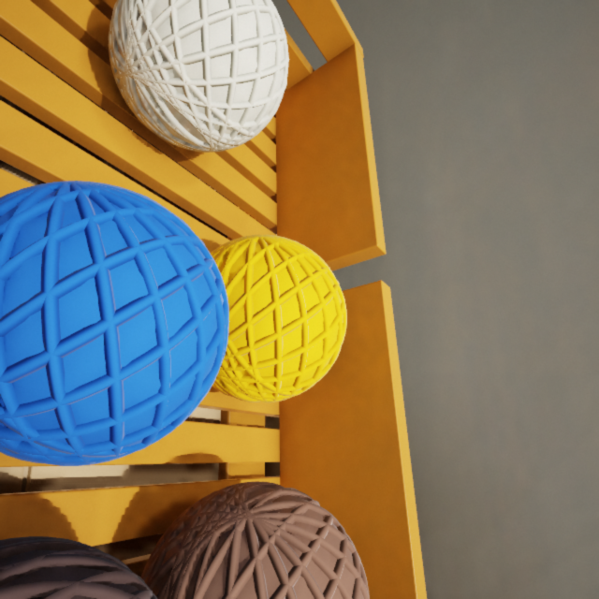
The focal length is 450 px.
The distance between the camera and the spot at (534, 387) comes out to 12.0 inches.
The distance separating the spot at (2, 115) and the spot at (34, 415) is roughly 5.5 inches.
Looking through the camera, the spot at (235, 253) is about 8.4 inches away.
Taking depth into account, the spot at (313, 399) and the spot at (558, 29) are 14.5 inches apart.
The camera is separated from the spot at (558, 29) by 14.8 inches.
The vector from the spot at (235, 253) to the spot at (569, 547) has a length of 10.4 inches.
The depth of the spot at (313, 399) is 11.6 inches.
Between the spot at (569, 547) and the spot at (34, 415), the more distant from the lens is the spot at (569, 547).
